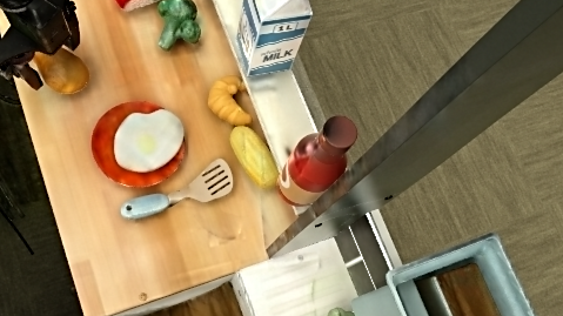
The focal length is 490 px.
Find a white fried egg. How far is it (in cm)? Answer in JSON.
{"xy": [147, 147], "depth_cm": 50.8}
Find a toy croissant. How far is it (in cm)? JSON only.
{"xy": [229, 109], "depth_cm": 52.3}
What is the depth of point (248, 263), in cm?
50.6
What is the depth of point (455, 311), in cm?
41.6
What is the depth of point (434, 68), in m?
1.27
